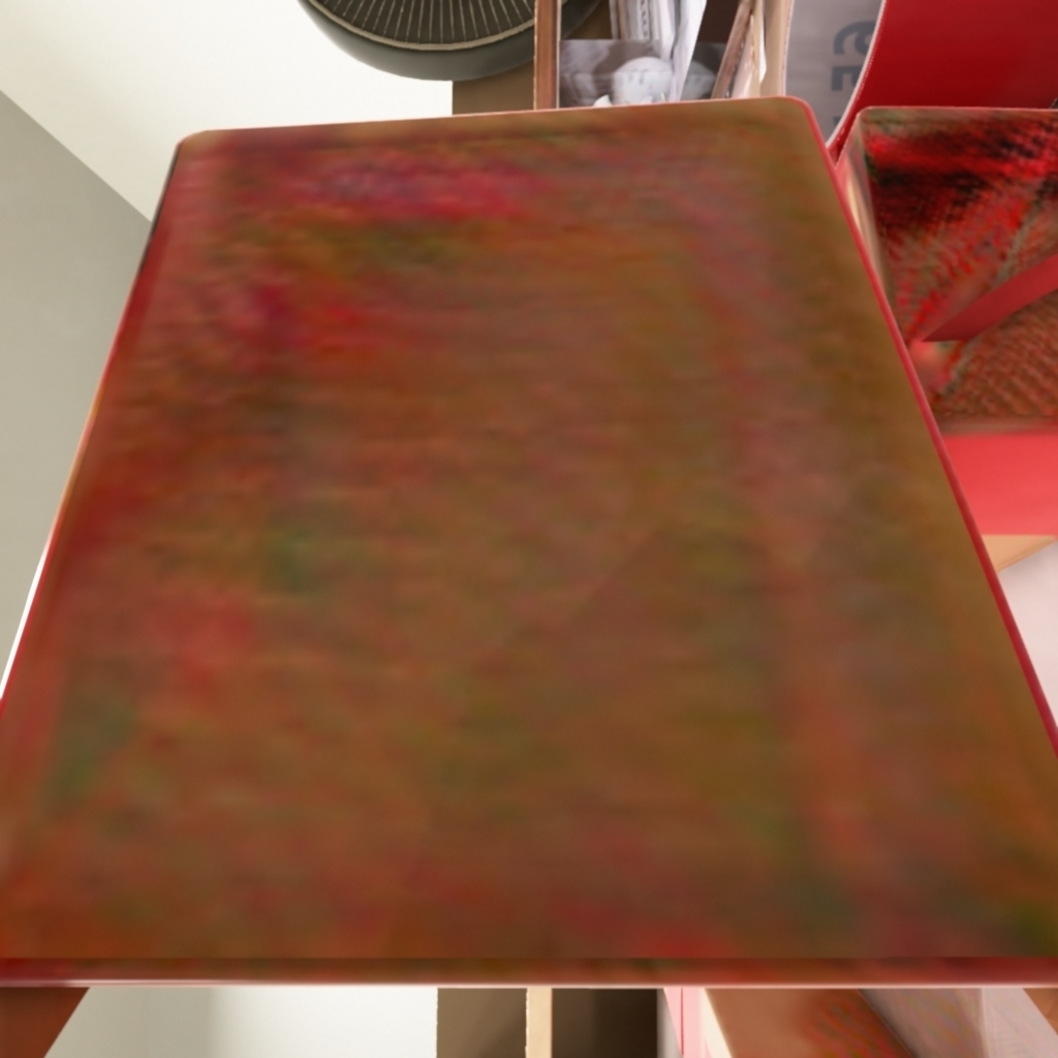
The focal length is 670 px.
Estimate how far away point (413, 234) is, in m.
0.063
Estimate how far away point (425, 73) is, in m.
0.974
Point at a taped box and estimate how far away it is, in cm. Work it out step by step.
Location: (663, 646)
Edges: (47, 541), (983, 541)
Apparent span = 983 - 47 = 936 px
Physical span ≈ 6.6 cm
Depth = focal length * physical span / apparent span = 670 * 6.6 / 936 = 4.7 cm
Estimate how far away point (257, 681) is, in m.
0.043
